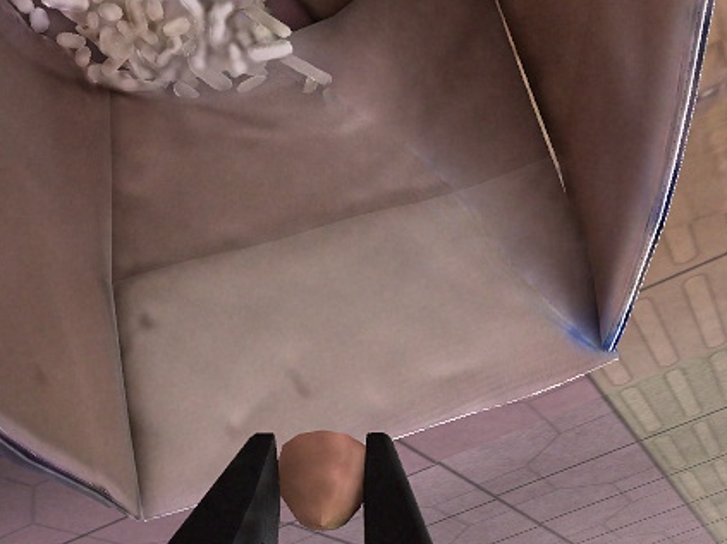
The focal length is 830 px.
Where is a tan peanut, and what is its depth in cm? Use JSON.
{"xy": [318, 500], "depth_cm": 11.7}
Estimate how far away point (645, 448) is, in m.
1.65
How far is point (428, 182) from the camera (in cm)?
49.2
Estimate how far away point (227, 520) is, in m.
0.09
